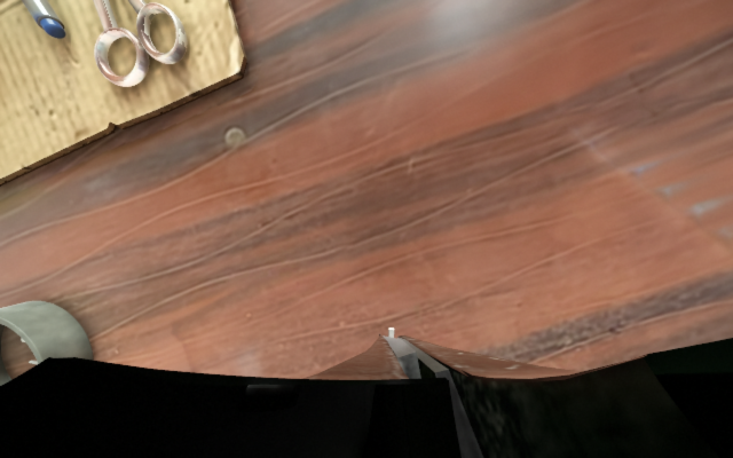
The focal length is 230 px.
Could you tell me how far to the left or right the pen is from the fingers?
17.2cm to the left
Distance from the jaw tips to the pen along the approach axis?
8.1cm
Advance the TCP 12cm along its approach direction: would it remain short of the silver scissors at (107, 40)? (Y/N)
N
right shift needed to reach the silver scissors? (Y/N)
N
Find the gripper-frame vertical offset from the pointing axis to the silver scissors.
11.5cm up
